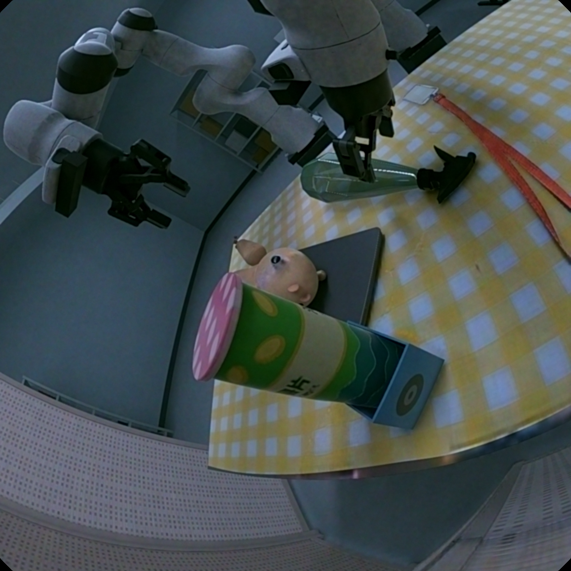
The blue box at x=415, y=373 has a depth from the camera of 20 cm.
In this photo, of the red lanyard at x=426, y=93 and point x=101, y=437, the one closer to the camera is the red lanyard at x=426, y=93.
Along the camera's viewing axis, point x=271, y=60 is 21 cm out.
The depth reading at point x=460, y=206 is 28 cm.
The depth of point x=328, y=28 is 14 cm.
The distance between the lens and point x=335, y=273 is 40 cm.
